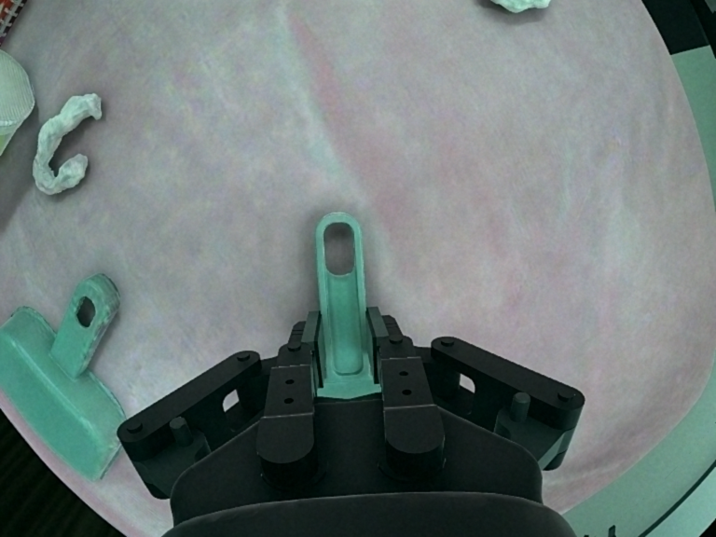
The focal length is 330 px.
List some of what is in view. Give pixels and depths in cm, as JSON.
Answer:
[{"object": "crumpled white scrap", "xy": [72, 114], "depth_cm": 11.7}, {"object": "pale green dustpan", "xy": [79, 436], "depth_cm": 15.2}]

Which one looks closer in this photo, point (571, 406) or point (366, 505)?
point (366, 505)

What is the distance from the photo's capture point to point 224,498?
0.05m

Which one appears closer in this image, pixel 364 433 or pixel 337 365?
pixel 364 433

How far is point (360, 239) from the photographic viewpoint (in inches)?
5.64

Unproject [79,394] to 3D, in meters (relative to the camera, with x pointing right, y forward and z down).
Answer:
(-0.188, 0.152, 0.085)

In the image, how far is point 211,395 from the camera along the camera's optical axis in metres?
0.09

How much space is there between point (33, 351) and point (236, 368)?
0.611 ft

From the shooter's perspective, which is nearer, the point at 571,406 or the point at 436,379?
the point at 571,406

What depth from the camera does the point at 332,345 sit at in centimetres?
15.7

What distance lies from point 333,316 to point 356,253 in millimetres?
33

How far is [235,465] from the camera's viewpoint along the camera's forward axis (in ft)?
0.20

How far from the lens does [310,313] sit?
151 millimetres

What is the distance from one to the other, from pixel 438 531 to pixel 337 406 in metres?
0.06

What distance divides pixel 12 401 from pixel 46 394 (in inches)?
4.03

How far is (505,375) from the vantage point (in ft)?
0.29

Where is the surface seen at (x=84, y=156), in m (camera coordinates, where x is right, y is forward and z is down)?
(-0.155, 0.131, -0.064)

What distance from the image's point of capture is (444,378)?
109mm
